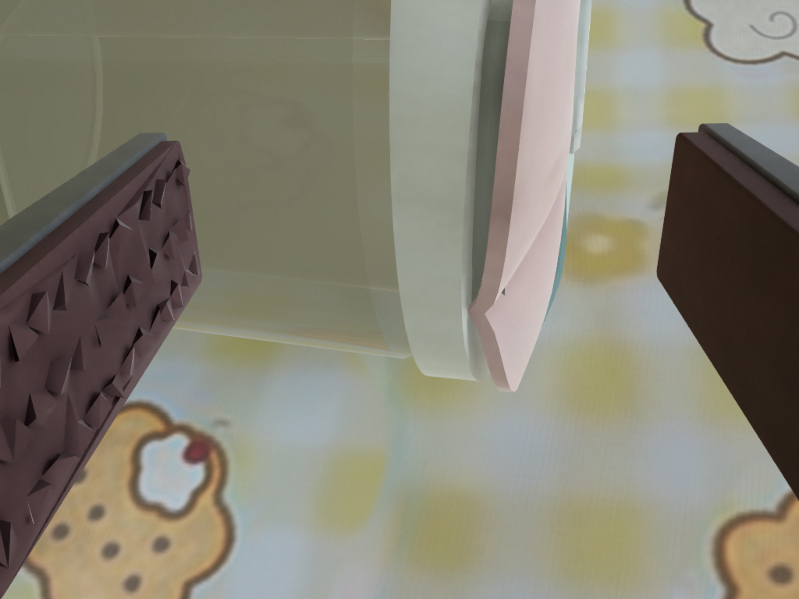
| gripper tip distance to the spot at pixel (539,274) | 4.8 centimetres |
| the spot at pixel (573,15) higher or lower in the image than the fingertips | Higher |
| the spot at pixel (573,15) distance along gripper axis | 2.8 centimetres |
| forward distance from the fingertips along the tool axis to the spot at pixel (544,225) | 3.7 centimetres |
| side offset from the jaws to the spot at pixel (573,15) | 2.1 centimetres to the right |
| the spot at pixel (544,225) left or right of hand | Right |
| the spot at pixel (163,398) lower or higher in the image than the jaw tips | Lower |
